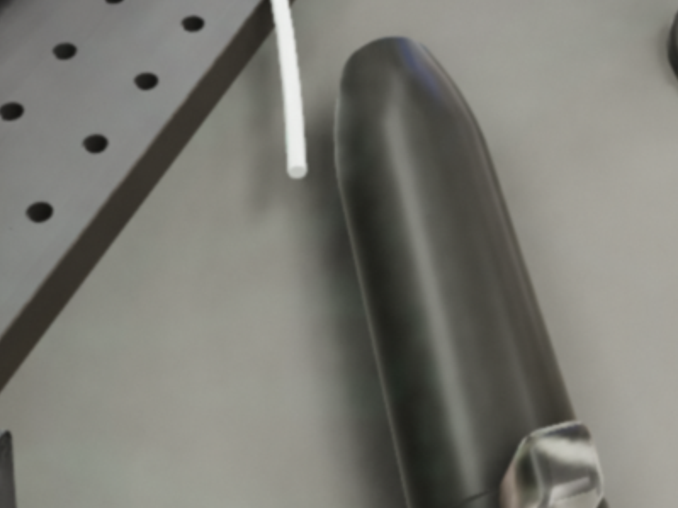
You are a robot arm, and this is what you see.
<question>Depth of the black cylinder at (474,400) from the viewer, in m?</question>
<answer>I'd estimate 0.263 meters.</answer>
<question>How far into the scene is point (14,194), counting from the camera, in m?</question>
<answer>0.324 meters from the camera.</answer>
<question>Which has the larger depth value, point (644,143) or point (405,209)?</question>
<answer>My answer is point (644,143).</answer>
